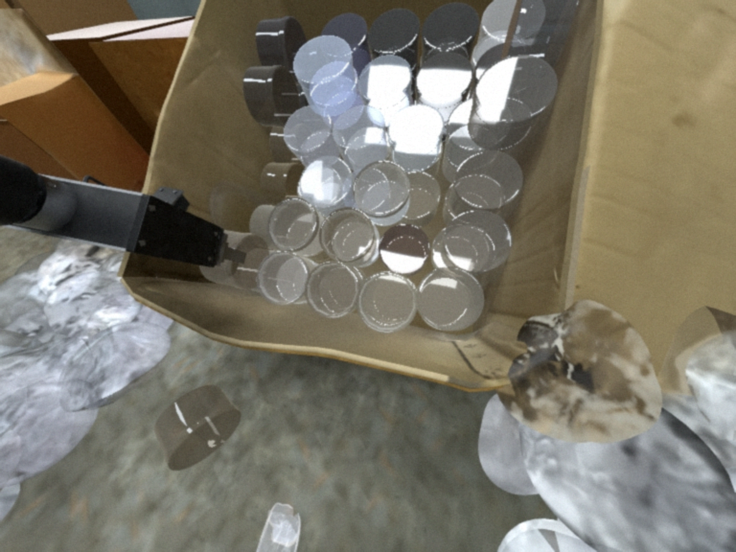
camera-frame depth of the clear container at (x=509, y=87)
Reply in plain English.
Its depth is about 29 cm.
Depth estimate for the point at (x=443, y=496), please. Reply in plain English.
32 cm, roughly.
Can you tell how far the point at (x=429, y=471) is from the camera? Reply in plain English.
I'd say 33 cm.
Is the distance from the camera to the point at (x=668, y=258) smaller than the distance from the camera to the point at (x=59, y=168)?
yes
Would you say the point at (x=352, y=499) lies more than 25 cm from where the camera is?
yes
